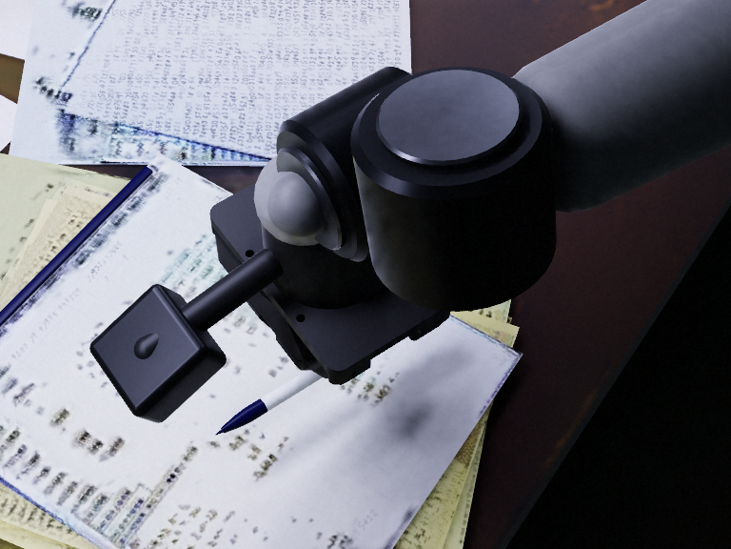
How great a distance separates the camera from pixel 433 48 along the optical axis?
85.1 centimetres

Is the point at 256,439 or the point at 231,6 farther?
the point at 231,6

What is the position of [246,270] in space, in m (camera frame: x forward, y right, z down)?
(0.559, -0.049, -0.002)

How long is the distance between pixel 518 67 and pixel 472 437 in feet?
0.86

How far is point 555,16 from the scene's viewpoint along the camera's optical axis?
86.8cm

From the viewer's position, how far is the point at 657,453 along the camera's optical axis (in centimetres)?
161.6

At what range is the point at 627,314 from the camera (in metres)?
0.75

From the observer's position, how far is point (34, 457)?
68.2 cm

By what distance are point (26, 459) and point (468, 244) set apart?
0.35 meters

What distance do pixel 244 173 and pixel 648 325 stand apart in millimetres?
250

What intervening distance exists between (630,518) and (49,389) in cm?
101.3

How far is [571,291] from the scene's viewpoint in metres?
0.75

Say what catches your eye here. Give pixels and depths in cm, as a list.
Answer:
- white pen [239, 418]: 65.7 cm

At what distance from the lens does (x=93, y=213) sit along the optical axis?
767 millimetres

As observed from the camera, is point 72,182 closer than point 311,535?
No

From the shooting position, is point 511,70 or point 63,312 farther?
point 511,70

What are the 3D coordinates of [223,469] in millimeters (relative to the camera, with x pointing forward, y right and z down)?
(680, -72, 98)

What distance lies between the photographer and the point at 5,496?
0.67 m
